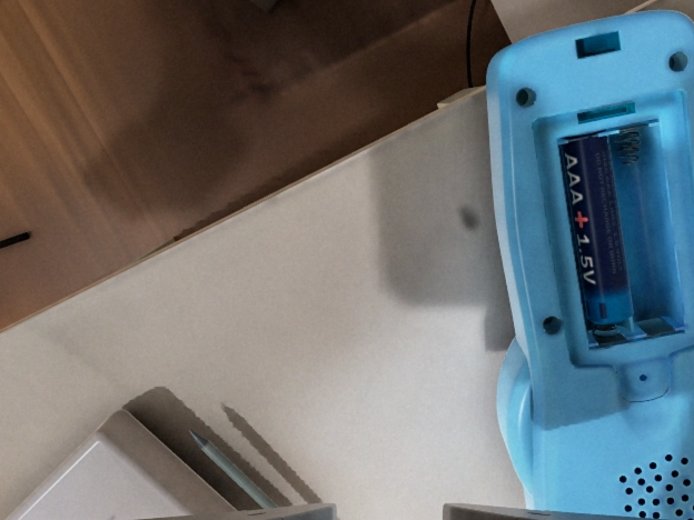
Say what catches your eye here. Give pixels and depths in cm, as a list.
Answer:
- blue battery (594, 268): 17.3 cm

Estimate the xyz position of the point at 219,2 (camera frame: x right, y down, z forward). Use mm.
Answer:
(-152, -308, 885)

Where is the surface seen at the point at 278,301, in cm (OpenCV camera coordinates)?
(-1.9, 1.1, 20.5)

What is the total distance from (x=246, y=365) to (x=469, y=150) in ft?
0.28

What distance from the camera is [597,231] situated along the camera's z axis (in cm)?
17.0

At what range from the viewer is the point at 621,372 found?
0.580 feet

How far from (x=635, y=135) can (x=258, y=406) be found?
0.12 meters

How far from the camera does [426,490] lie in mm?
215

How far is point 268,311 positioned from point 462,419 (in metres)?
0.06

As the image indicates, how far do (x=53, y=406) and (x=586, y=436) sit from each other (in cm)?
14.6

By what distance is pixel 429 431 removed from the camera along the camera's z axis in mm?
211

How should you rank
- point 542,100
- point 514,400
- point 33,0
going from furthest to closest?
1. point 33,0
2. point 514,400
3. point 542,100

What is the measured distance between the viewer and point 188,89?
90.6 centimetres

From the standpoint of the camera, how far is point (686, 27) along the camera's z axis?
0.16 metres

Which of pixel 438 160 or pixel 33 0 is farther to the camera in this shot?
pixel 33 0

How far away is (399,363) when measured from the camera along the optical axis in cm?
20.8

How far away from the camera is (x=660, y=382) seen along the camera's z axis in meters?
0.18

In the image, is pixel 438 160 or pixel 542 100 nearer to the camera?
pixel 542 100
